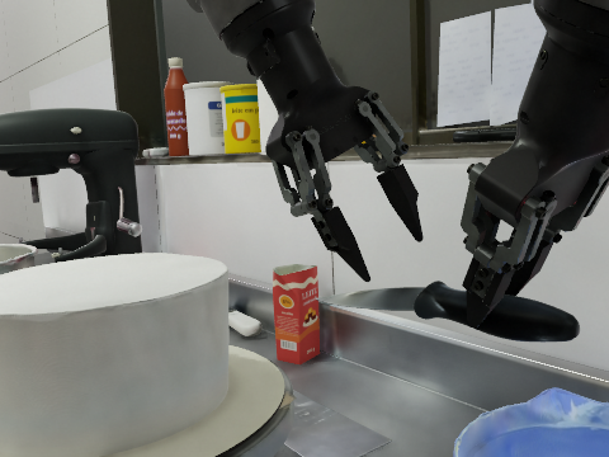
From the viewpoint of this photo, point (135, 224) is 1.16 meters away.
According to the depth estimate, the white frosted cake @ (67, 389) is 0.36 meters from the camera.
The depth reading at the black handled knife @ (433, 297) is 0.38 meters.
